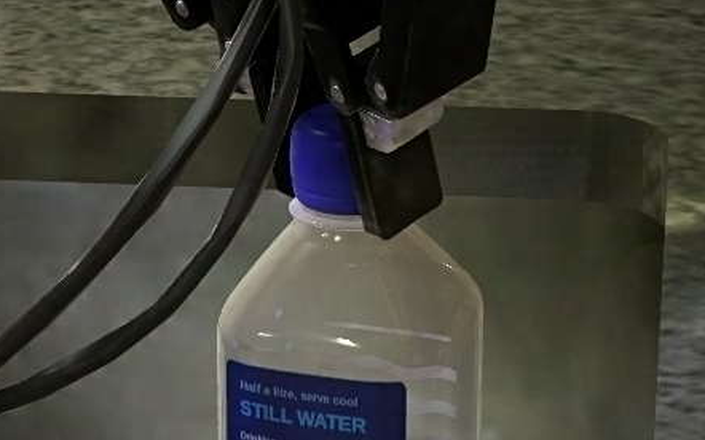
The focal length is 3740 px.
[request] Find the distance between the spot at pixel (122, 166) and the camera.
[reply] 1.50 m
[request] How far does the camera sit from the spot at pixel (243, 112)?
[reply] 1.49 m
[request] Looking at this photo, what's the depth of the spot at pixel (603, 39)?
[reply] 1.56 m
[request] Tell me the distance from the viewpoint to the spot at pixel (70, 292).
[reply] 0.74 m
